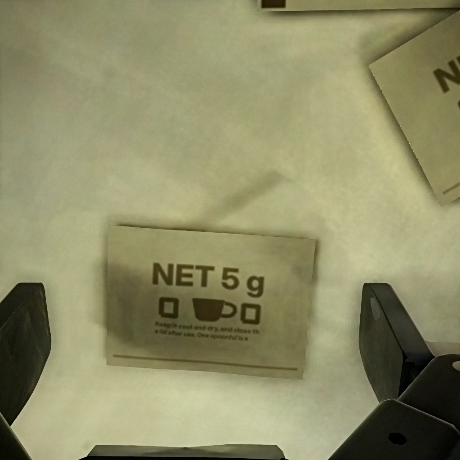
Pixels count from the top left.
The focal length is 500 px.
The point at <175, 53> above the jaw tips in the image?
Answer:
yes
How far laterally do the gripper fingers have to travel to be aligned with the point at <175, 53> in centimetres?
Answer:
0.9 to the left
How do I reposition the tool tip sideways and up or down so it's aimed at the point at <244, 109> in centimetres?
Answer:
1.1 to the right, 5.4 up
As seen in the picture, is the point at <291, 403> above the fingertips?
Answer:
no
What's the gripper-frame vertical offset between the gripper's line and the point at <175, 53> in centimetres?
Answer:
6.9 up
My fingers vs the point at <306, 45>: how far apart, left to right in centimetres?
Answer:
2.9 to the right
